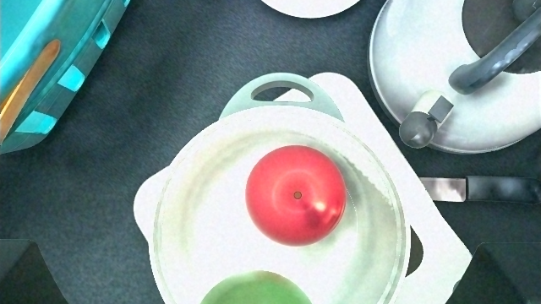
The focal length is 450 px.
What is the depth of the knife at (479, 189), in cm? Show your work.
Actual size ≈ 1.6 cm
Endpoints: (479, 200), (480, 175)
Apparent size = √((480 − 479)² + (200 − 175)²) = 25 px
Distance from the camera = focal length × actual size ÷ apparent size = 450 × 1.6 ÷ 25 = 28.8 cm
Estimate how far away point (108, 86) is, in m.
0.30
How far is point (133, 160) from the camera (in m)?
0.29
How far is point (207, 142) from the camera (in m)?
0.21
